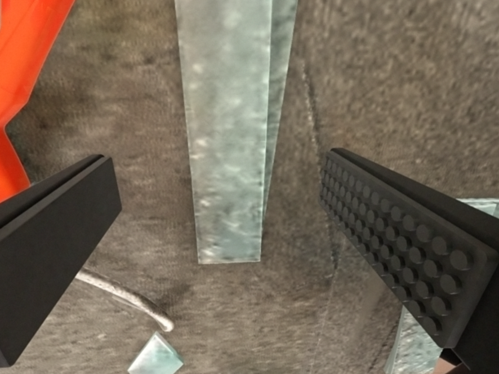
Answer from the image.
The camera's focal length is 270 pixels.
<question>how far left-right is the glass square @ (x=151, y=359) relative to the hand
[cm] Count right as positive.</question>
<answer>-5.5</answer>
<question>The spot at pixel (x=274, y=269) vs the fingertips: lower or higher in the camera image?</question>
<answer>Lower</answer>
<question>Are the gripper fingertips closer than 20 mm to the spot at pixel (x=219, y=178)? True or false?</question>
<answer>False</answer>
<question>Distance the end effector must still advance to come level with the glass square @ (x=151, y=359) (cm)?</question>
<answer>4.0</answer>
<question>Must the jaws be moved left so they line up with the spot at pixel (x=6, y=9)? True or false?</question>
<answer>True</answer>
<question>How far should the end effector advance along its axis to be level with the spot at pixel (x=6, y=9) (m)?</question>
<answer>0.005</answer>
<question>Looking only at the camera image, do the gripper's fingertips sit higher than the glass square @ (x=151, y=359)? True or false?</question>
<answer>True</answer>
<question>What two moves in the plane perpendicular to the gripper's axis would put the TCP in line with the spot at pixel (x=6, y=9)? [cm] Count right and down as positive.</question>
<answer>-6.8, -5.4</answer>
